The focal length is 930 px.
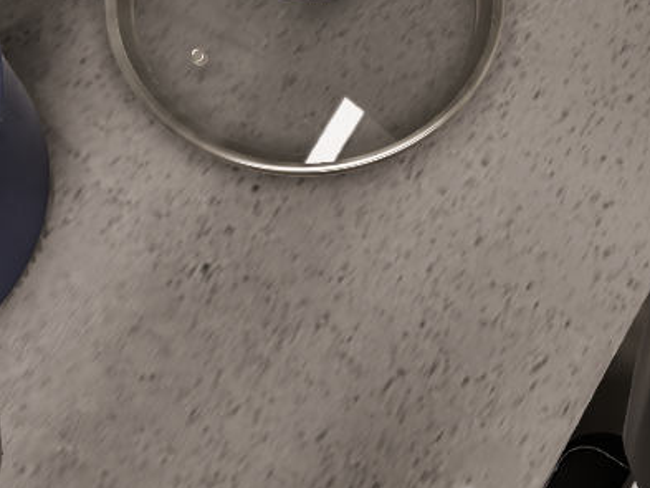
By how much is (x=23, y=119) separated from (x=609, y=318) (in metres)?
0.232

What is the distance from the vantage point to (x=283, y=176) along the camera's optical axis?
0.375 meters

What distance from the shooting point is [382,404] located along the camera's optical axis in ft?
1.141

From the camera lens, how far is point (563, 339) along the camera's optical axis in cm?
35.6

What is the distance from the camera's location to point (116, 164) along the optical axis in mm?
376

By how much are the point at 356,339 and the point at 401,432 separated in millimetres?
38

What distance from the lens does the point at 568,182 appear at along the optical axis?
1.229ft

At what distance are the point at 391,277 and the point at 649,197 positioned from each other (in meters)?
0.110

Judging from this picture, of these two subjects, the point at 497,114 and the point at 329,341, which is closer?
the point at 329,341

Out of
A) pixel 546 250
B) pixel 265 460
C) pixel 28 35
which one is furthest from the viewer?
pixel 28 35

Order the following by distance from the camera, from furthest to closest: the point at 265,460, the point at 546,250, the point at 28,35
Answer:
the point at 28,35 → the point at 546,250 → the point at 265,460

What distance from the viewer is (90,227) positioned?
0.367m

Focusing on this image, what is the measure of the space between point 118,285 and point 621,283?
19.6 centimetres

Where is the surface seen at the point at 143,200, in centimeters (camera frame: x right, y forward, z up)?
(-7.3, 37.1, 1.7)

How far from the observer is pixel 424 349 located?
35.4 centimetres

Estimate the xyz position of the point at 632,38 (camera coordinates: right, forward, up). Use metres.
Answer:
(0.131, 0.395, 0.088)

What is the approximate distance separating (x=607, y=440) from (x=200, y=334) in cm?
83.4

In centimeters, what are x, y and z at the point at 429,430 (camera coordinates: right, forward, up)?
(3.8, 34.5, -6.9)

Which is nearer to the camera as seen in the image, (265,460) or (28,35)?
(265,460)

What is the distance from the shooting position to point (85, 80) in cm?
38.7

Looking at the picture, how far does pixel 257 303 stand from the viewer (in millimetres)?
359
